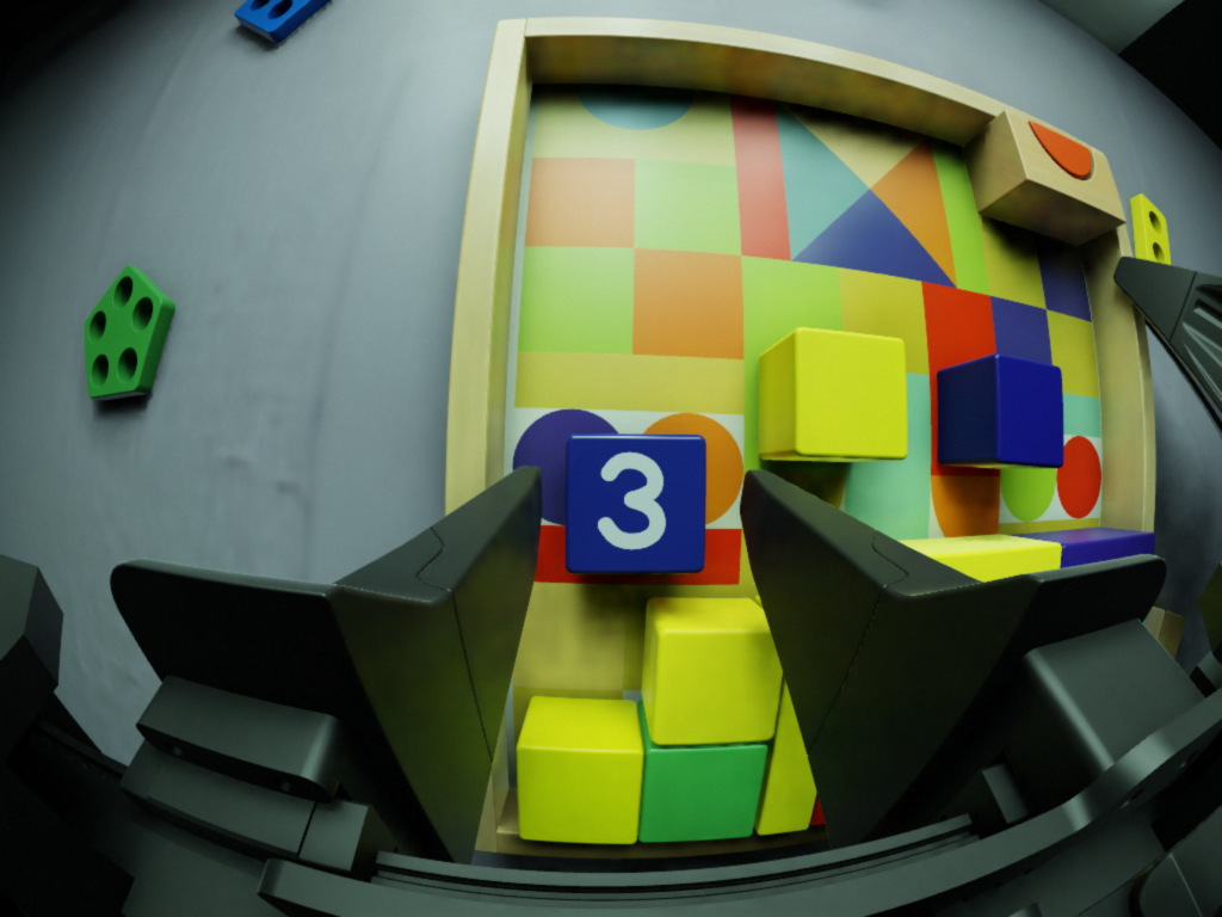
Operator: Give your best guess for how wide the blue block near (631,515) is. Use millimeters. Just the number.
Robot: 29
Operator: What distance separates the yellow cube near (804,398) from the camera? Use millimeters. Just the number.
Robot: 109
